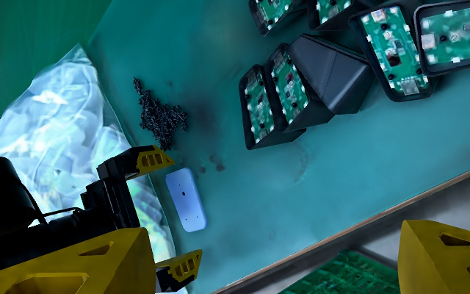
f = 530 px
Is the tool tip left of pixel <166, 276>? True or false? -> False
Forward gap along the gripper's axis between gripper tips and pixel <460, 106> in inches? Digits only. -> 9.4
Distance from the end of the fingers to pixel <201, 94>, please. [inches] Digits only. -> 17.5
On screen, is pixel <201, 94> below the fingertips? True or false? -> False
